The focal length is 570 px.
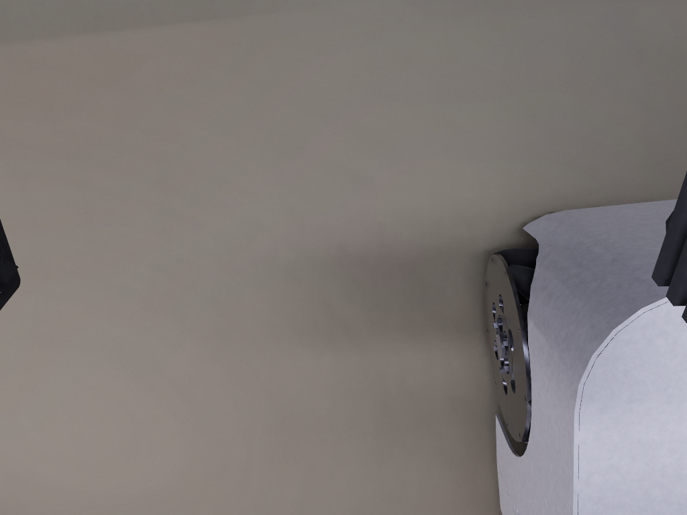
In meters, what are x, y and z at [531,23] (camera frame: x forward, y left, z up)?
(0.591, -0.195, 0.244)

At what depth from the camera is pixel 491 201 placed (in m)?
0.640

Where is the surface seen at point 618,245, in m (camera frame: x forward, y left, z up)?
(0.445, -0.215, 0.009)

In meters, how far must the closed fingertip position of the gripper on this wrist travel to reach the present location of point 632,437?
0.367

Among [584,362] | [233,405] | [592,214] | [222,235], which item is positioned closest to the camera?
[584,362]

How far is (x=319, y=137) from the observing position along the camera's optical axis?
63.2 centimetres

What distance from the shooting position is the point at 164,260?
678 millimetres

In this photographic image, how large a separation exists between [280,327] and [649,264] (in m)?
0.423

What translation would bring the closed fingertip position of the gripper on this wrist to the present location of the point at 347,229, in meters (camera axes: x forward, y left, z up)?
(0.586, -0.006, 0.029)

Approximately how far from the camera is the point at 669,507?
1.231ft

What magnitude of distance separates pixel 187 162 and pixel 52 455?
0.441 metres

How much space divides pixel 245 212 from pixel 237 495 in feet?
1.254

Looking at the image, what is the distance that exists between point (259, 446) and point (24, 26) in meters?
0.564

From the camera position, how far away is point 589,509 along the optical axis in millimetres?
379

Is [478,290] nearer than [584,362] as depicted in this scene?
No

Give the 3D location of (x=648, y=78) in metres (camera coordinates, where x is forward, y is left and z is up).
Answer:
(0.598, -0.321, 0.189)

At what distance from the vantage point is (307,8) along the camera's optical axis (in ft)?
1.964

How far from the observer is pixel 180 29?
611 millimetres

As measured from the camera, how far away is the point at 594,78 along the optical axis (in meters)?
0.601

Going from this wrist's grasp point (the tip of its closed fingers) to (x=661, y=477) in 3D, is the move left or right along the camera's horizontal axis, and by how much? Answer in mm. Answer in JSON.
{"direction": "right", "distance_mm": 208}

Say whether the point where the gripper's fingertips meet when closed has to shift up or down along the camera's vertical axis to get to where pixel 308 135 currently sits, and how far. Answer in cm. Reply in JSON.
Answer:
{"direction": "up", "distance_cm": 13.3}

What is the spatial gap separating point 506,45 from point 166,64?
1.201ft

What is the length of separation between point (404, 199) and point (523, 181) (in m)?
0.134

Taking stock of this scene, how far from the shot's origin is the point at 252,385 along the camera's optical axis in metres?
0.714

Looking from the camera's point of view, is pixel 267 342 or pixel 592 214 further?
pixel 267 342

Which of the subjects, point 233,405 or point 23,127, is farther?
point 233,405

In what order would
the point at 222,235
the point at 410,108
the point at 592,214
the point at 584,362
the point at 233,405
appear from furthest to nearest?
the point at 233,405 > the point at 222,235 > the point at 410,108 > the point at 592,214 > the point at 584,362
